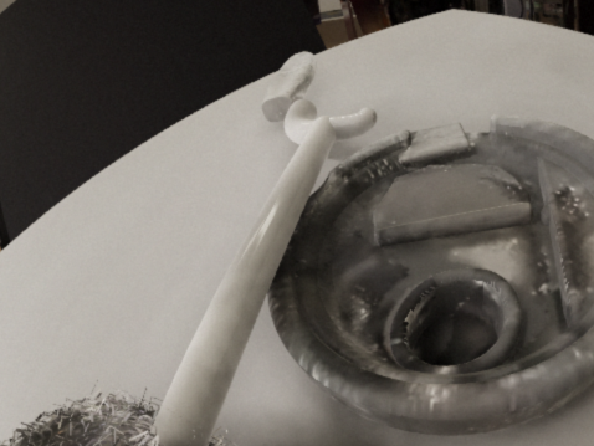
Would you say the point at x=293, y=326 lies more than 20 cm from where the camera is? No.
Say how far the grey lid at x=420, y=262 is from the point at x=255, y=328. Roughly 4.5 cm.
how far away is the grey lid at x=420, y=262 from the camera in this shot Roughly 8.0 cm.
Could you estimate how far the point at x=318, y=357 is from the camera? Roughly 6.1 cm.
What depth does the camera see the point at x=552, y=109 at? Roughly 13.0 cm.
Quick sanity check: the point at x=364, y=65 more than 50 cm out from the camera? No.
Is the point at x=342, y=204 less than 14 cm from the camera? Yes.
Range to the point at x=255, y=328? Roughly 9.4 cm.
